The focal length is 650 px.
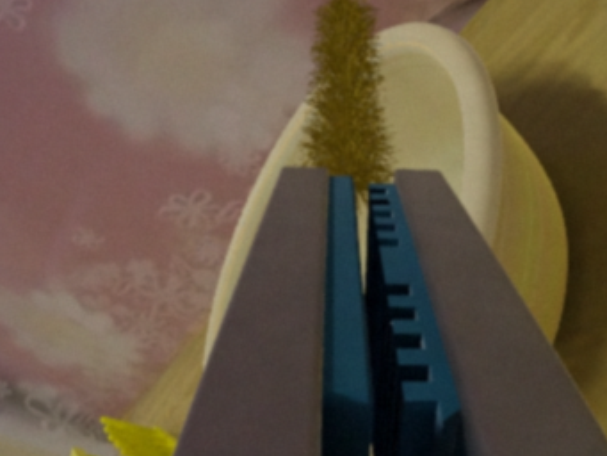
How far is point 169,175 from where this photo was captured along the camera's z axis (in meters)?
0.507

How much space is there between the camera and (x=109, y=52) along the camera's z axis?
42.9 cm

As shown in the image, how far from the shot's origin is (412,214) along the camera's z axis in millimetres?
63

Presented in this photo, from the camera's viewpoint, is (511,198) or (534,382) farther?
(511,198)

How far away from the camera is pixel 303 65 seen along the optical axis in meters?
0.427

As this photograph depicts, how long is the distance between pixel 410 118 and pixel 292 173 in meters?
0.270

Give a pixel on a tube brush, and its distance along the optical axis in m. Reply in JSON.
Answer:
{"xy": [344, 18], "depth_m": 0.172}

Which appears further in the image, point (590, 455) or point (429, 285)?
point (429, 285)

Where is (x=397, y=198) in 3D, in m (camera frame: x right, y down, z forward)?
(0.011, -0.003, 0.072)

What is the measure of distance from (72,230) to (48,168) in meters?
0.070

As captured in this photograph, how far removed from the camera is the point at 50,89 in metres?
0.448

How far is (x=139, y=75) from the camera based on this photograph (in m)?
0.444

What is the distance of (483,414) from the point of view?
0.033m

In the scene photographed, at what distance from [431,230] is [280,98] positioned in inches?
15.79

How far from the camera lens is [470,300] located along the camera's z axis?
4.6cm

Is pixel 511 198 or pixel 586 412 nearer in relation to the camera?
pixel 586 412

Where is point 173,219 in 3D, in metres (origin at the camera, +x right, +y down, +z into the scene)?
(-0.110, -0.007, 0.540)

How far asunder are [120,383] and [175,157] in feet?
1.252
